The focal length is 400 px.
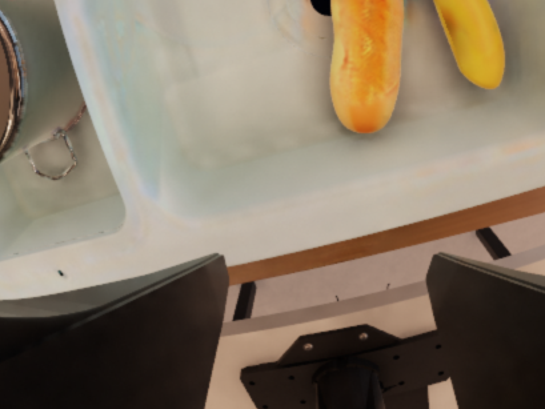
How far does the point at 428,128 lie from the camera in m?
0.187

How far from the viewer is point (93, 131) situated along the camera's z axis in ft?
0.724

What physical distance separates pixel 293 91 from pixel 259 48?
1.15 inches

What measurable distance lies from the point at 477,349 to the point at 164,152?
0.171m

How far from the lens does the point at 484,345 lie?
0.068 metres

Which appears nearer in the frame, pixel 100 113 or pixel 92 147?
pixel 100 113

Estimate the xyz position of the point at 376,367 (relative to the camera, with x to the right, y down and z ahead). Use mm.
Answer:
(92, 150, 342)

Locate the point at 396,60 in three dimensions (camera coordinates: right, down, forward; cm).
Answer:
(5.8, -6.8, 17.6)

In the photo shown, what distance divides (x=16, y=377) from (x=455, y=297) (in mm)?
85

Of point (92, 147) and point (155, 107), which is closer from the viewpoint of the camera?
point (155, 107)

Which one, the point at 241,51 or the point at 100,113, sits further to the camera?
the point at 241,51

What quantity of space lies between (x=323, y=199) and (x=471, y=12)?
0.111m

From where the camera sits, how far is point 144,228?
18.3 cm

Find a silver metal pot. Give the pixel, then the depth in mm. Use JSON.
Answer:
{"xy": [19, 79], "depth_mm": 145}

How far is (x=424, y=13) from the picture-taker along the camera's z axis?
0.598ft

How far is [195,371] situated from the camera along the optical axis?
8.0 centimetres

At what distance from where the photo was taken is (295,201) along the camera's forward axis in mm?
170

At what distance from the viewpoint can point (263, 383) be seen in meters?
0.367
